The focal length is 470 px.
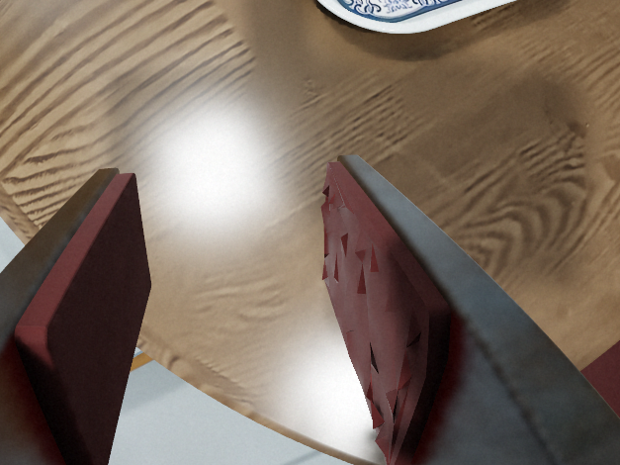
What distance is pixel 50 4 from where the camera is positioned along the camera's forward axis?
21.2cm

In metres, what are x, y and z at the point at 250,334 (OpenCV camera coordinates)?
(-0.026, 0.046, 0.206)

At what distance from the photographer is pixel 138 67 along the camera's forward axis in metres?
0.209

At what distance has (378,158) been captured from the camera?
0.204 metres

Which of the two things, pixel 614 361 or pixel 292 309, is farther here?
pixel 614 361

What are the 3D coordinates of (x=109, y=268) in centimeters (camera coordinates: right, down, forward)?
(-2.4, 0.4, 5.1)

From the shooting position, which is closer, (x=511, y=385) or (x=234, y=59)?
(x=511, y=385)

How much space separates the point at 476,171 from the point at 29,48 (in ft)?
0.793

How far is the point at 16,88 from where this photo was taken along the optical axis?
0.212 m

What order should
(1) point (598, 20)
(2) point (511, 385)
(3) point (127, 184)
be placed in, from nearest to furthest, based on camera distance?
(2) point (511, 385) → (3) point (127, 184) → (1) point (598, 20)

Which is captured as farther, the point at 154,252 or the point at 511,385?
the point at 154,252

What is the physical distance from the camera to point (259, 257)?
0.206m

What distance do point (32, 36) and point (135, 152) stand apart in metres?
0.102

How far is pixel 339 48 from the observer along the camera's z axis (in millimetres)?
206

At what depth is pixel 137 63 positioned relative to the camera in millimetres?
209

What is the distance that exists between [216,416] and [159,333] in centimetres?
82.0

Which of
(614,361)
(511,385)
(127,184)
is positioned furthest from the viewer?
(614,361)

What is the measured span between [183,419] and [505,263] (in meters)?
0.914

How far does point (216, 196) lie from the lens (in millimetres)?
207

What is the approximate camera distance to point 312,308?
0.205 meters

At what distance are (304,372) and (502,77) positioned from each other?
166mm

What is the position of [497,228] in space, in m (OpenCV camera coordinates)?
(0.086, -0.002, 0.202)
